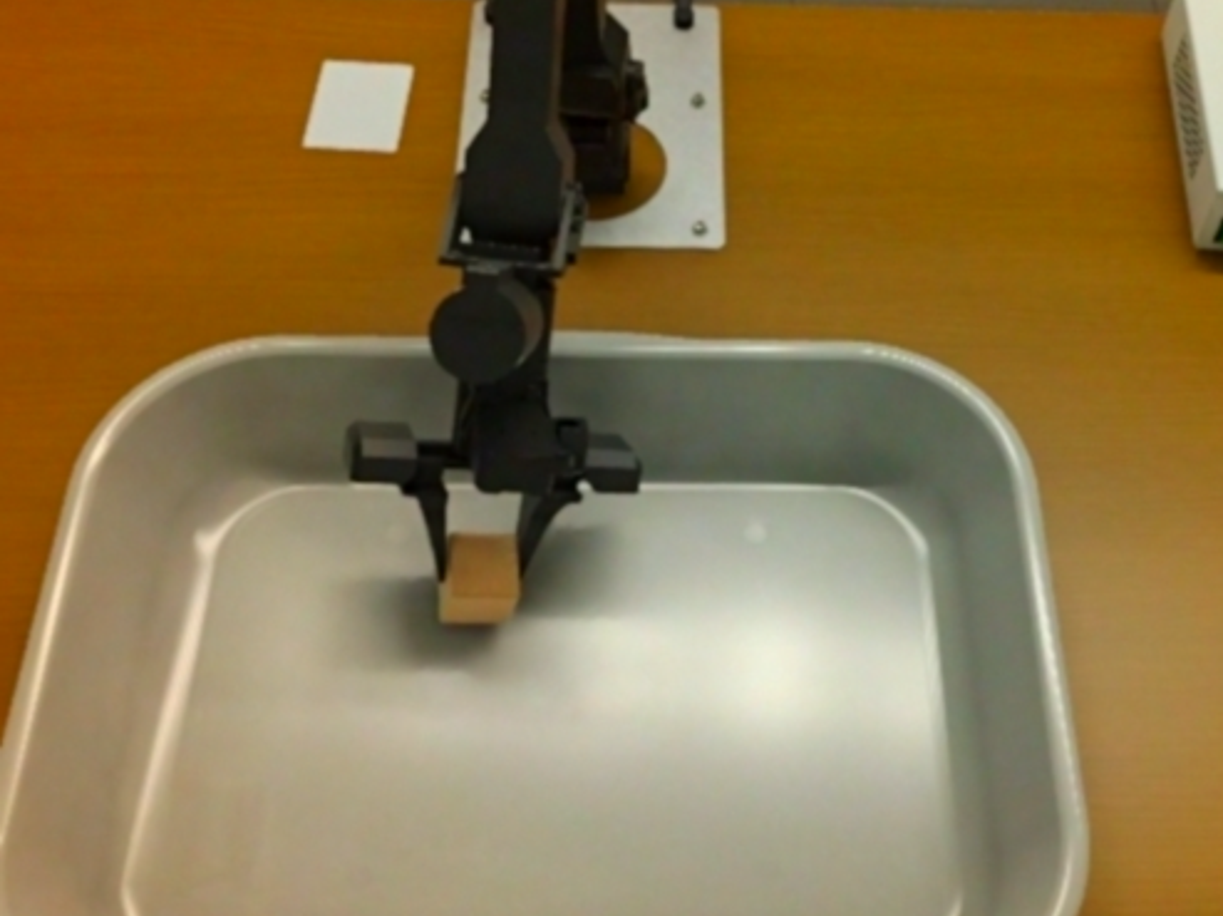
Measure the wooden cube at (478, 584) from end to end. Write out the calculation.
Actual size ~ 6.1 cm
Edge pixels: (478, 533), (478, 622)
Size in the image = 622 - 533 = 89 px
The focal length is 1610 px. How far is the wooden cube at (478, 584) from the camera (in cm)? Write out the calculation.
Distance from the camera = focal length * actual size / size in the image = 1610 * 6.1 / 89 = 110.3 cm
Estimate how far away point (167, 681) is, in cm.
105.0
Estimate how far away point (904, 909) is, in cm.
100.0
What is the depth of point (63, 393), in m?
1.180
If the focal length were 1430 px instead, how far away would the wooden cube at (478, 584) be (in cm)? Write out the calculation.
Distance from the camera = focal length * actual size / size in the image = 1430 * 6.1 / 89 = 98.0 cm
